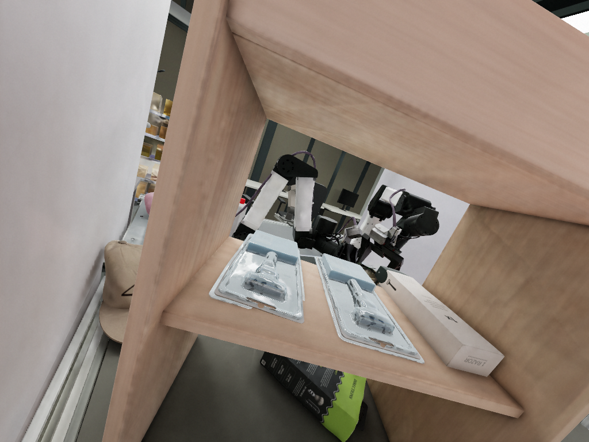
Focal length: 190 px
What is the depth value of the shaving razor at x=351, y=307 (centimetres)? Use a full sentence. The estimated depth of the shaving razor at x=351, y=307 from the camera is 25.6 cm.
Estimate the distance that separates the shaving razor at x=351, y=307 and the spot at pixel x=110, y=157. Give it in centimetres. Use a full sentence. The spot at pixel x=110, y=157 lies at a distance from the shaving razor at x=351, y=307 of about 45.6 cm.
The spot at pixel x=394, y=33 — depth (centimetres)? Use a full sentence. Seen from the camera, the spot at pixel x=394, y=33 lies at a depth of 10.4 cm.
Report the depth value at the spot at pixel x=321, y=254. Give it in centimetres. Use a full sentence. The camera depth at the spot at pixel x=321, y=254 is 107.5 cm.
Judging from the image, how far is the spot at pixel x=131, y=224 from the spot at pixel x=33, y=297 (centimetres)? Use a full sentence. The direct distance between the spot at pixel x=131, y=224 and the spot at pixel x=33, y=297 works out to 56.6 cm.
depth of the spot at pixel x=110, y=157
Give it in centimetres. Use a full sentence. The estimated depth of the spot at pixel x=110, y=157 from the camera is 32.9 cm.
